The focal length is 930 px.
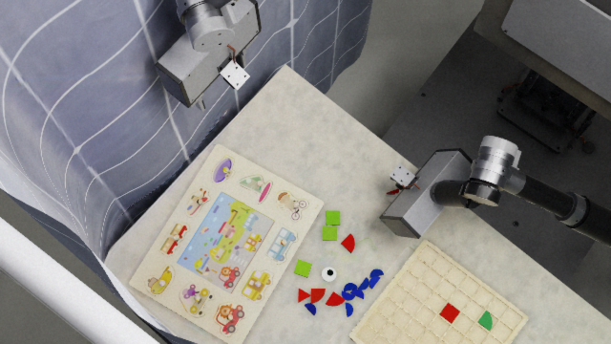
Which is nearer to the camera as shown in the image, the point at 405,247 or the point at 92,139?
the point at 92,139

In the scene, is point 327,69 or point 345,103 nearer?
point 327,69

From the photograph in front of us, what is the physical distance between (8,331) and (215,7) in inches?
57.93

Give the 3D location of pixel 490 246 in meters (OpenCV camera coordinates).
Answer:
(0.320, 0.128, 1.607)

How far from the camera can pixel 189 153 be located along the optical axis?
167.5 centimetres

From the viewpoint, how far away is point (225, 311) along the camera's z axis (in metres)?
1.56

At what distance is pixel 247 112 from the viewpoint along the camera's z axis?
167.6 cm

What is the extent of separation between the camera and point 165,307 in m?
1.57

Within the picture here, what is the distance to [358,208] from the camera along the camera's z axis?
1624 mm

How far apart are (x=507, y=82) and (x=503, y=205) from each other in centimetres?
29.0

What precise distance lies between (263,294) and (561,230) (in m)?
0.76

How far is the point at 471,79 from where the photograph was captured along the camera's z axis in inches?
82.68

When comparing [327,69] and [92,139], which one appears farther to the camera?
[327,69]

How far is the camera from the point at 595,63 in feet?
4.05

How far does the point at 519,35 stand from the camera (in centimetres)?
130.0

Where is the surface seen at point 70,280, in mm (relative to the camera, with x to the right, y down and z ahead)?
(-128, 59, 505)

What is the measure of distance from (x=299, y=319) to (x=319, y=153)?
0.30 m

